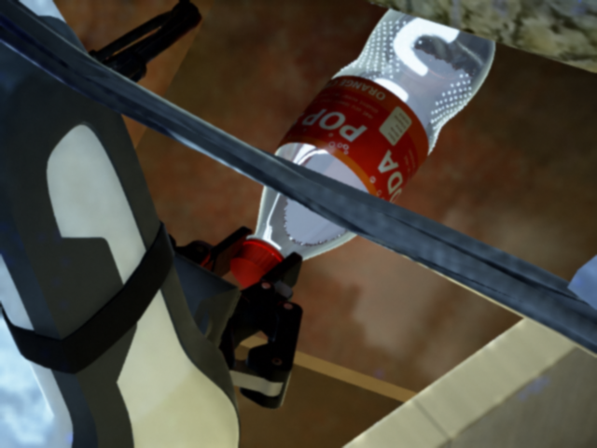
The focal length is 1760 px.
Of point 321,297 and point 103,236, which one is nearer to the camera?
point 103,236

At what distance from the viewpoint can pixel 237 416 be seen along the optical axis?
2.290 ft

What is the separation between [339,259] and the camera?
103.9 centimetres

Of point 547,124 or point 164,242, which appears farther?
point 547,124

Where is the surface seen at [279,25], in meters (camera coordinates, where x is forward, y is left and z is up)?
(1.133, 0.012, 0.127)

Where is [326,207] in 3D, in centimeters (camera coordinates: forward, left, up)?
(33.0, -0.5, 0.3)

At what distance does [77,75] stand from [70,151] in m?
0.171

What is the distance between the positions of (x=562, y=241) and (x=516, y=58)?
13.9 cm

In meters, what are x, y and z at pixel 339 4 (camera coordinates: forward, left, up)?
(1.144, -0.026, 0.143)

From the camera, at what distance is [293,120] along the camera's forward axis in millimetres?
1093

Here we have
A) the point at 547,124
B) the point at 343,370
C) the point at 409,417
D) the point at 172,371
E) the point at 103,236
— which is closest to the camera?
the point at 409,417

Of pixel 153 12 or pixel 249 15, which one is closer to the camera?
pixel 153 12

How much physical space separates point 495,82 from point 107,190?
1.860ft

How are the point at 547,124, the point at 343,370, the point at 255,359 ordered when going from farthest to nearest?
the point at 547,124, the point at 343,370, the point at 255,359

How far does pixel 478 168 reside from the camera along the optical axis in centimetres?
107.6

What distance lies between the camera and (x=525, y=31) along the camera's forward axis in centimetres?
60.9

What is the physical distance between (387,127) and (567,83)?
167 mm

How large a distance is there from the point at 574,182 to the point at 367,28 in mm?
171

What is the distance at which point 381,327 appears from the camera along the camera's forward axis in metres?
1.015

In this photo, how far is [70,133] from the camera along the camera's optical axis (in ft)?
1.837

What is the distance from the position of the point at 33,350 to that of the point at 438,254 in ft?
1.044

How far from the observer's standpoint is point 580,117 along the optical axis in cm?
109.9

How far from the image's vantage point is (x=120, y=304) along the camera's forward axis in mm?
603
